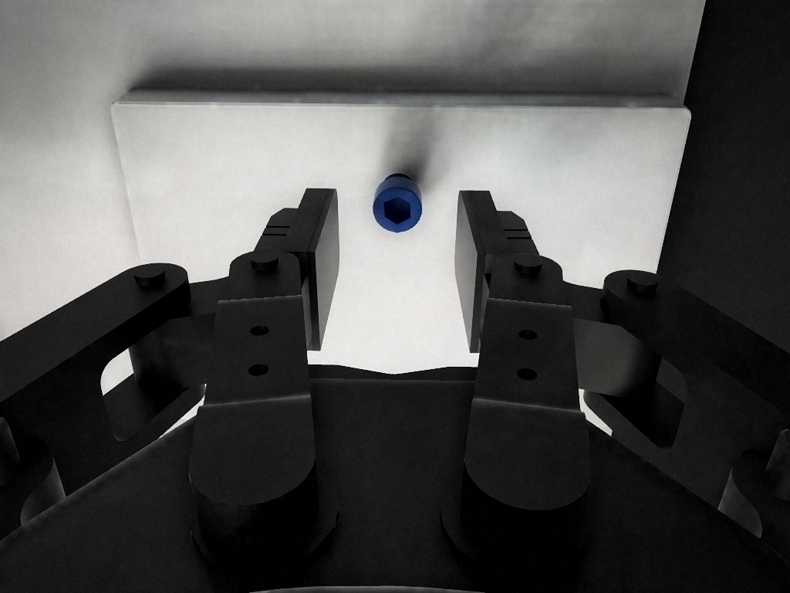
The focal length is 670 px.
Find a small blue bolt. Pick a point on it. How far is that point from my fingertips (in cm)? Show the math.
Where the fingertips would meet: at (397, 238), depth ≈ 15.6 cm
Small blue bolt: at (391, 212), depth ≈ 17.6 cm
Forward = object depth − fingertip depth = 17.6 − 15.6 = 2.0 cm
Right of the fingertips ≈ -0.1 cm
Down from the fingertips ≈ -0.8 cm
Straight-line distance = √(forward² + right² + down²) = √(2.0² + (-0.1)² + (-0.8)²) = 2.2 cm
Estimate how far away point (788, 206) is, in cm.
20.5
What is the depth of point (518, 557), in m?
0.063
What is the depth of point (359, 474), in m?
0.075
